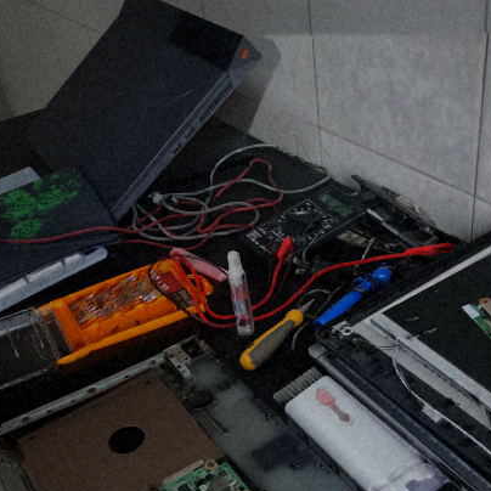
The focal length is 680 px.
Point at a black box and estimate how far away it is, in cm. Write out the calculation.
Pixel: (157, 88)
Edge pixels: (72, 166), (203, 18)
Apparent span = sqrt((203 - 72)^2 + (166 - 18)^2) = 198 px
Actual span: about 24.3 cm
Distance = focal length * actual span / apparent span = 680 * 24.3 / 198 = 83.5 cm
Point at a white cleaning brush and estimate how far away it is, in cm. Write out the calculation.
Pixel: (346, 433)
Edge pixels: (320, 457), (367, 409)
Apparent span = sqrt((367 - 320)^2 + (457 - 409)^2) = 67 px
Actual span: about 4.8 cm
Distance = focal length * actual span / apparent span = 680 * 4.8 / 67 = 48.7 cm
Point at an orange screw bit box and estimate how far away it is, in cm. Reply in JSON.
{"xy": [122, 306], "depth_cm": 65.0}
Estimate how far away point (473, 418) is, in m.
0.451
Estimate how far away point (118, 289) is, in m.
0.672
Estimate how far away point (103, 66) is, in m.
0.938
